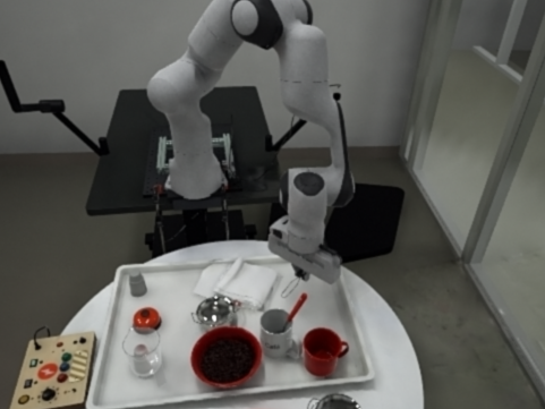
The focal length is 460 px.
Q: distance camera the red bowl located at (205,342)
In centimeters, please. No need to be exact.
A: about 112 centimeters
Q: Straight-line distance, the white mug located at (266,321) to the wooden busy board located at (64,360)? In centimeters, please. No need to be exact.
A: about 48 centimeters
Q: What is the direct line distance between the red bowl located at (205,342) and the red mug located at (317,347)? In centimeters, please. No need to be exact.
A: about 28 centimeters
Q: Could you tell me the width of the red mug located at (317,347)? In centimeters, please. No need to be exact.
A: about 9 centimeters
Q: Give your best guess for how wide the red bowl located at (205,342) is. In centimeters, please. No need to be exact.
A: about 16 centimeters
